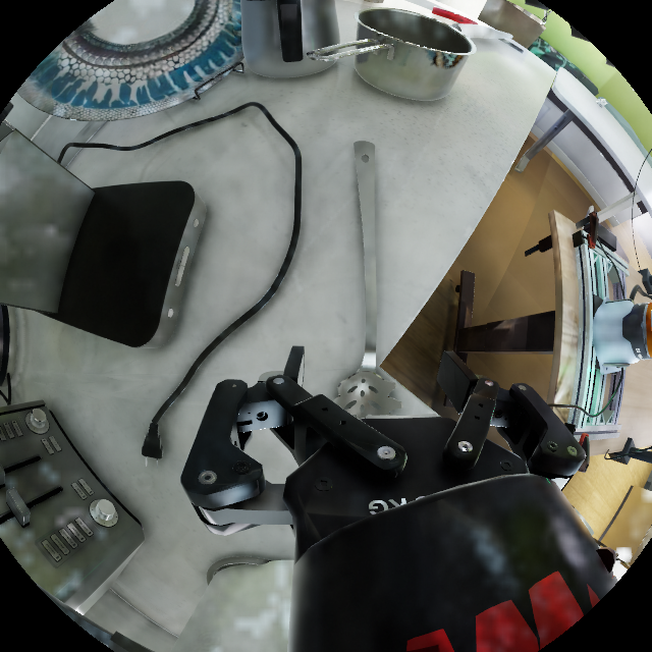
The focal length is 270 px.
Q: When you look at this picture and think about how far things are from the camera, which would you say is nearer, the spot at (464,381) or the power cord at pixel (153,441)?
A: The spot at (464,381)
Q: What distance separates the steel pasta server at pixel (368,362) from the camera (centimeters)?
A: 21.7 centimetres
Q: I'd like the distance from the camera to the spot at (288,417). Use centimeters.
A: 11.2 centimetres
